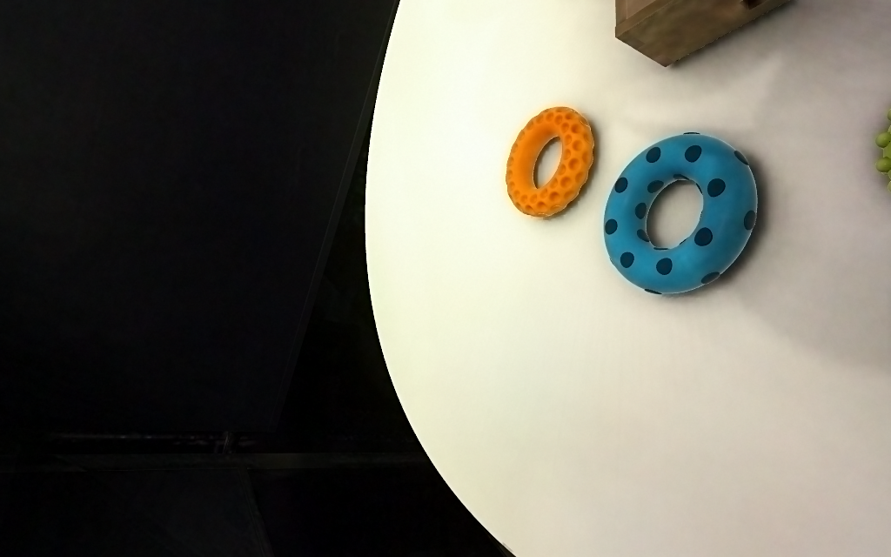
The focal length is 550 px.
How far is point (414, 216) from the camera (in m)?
0.64
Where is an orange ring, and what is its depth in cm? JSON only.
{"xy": [574, 157], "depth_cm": 40.5}
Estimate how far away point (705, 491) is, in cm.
30.5
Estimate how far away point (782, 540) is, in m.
0.27
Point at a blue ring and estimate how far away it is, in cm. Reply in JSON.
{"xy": [735, 195], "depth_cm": 29.3}
